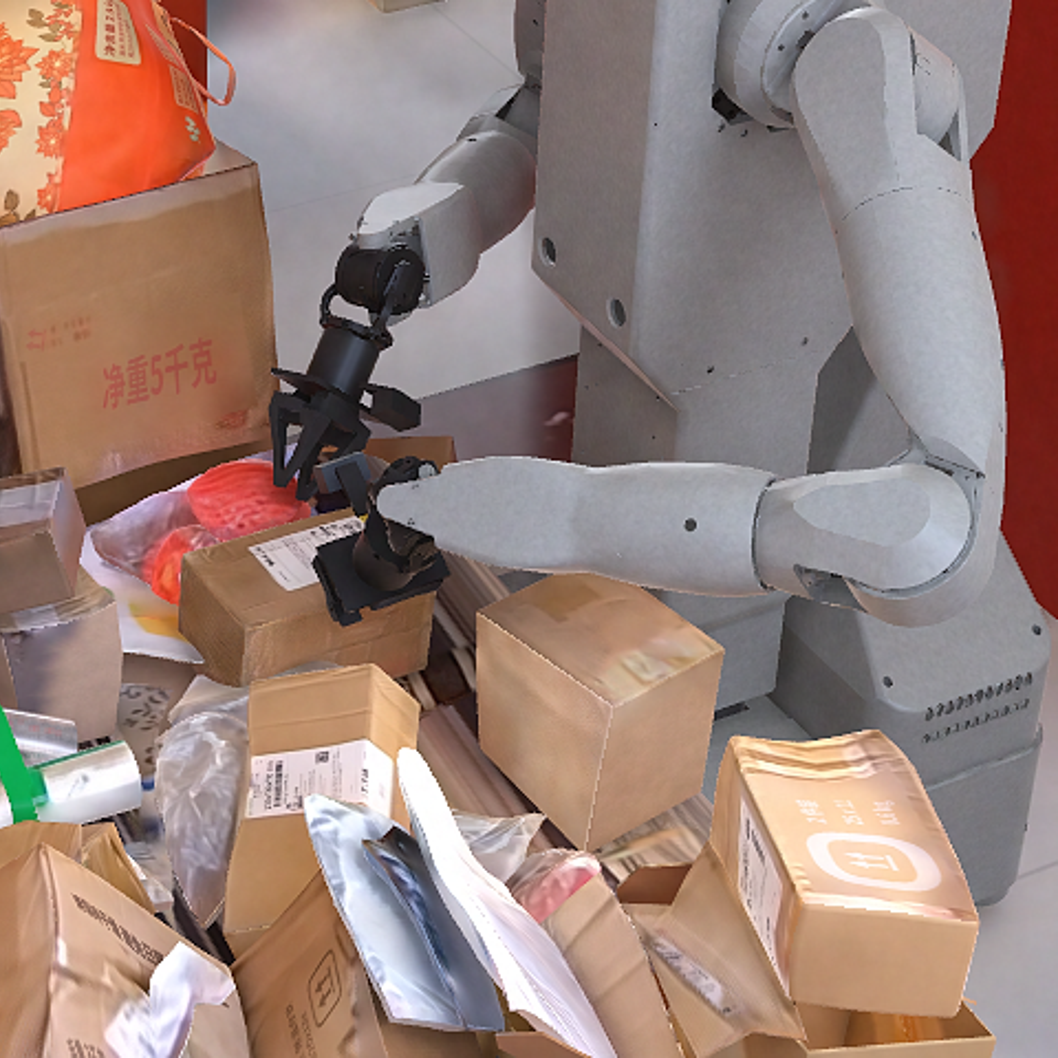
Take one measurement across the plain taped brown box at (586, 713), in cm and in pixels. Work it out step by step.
True size ≈ 21.2 cm
Edge pixels: (478, 713), (713, 713)
Size in pixels = 713 - 478 = 235 px
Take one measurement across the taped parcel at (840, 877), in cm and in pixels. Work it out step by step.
True size ≈ 15.0 cm
Edge pixels: (751, 919), (943, 830)
Size in pixels = √((943 - 751)² + (919 - 830)²) = 212 px
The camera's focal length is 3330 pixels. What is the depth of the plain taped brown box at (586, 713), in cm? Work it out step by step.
Distance from the camera = focal length · true size / size in pixels = 3330 · 21.2 / 235 = 300.4 cm
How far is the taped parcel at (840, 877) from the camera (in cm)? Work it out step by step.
Distance from the camera = focal length · true size / size in pixels = 3330 · 15.0 / 212 = 235.6 cm
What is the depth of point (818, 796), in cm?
240.1
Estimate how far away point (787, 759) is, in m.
2.457
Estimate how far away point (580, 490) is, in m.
2.677
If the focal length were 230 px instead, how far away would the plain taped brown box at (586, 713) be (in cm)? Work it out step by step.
Distance from the camera = focal length · true size / size in pixels = 230 · 21.2 / 235 = 20.7 cm
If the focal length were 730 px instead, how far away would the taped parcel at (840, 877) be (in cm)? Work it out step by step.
Distance from the camera = focal length · true size / size in pixels = 730 · 15.0 / 212 = 51.7 cm
